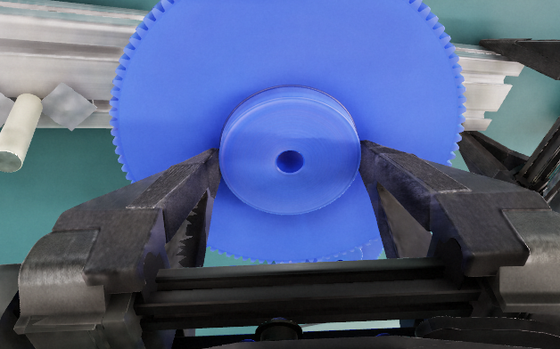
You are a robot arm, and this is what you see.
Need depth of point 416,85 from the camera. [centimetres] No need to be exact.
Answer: 15 cm
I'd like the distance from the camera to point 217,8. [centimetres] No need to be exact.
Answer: 13 cm
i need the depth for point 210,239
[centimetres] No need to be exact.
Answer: 20 cm
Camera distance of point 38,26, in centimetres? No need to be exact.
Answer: 18 cm
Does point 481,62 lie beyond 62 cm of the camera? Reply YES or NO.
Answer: NO
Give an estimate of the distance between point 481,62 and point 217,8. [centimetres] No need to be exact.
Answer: 22 cm
